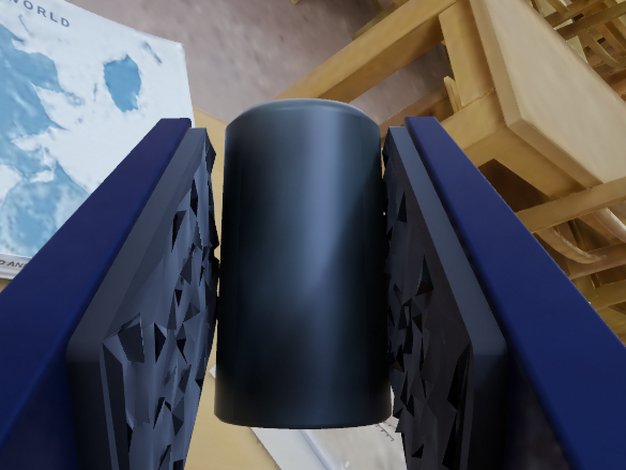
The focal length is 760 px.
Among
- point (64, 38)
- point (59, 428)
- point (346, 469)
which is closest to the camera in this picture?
point (59, 428)

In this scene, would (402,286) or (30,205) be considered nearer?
(402,286)

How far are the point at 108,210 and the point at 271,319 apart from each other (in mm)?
24

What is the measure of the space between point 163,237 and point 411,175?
2.5cm

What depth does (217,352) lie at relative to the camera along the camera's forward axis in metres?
0.085

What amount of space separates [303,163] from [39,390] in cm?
4.7

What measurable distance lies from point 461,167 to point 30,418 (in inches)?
1.83

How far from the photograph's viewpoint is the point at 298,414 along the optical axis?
7.7 centimetres

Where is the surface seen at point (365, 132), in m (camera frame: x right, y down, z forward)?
(0.006, -0.012, 0.085)

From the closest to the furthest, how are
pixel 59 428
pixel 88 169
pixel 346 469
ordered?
pixel 59 428 → pixel 88 169 → pixel 346 469

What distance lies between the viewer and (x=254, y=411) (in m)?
0.079

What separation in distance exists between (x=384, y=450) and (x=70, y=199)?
1.075 ft

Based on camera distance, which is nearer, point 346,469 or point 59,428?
point 59,428

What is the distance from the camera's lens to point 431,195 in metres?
0.066

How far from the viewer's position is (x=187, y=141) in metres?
0.083

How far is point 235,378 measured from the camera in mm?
81

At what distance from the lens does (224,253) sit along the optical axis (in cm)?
8.5

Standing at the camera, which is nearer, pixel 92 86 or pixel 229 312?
pixel 229 312

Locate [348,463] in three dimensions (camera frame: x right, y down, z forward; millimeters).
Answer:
(26, 170, 564)

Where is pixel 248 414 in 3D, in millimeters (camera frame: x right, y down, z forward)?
(-7, 19, 79)

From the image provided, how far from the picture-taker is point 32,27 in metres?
0.488

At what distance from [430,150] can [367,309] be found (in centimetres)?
1.8

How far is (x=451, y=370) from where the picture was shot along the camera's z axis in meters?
0.046
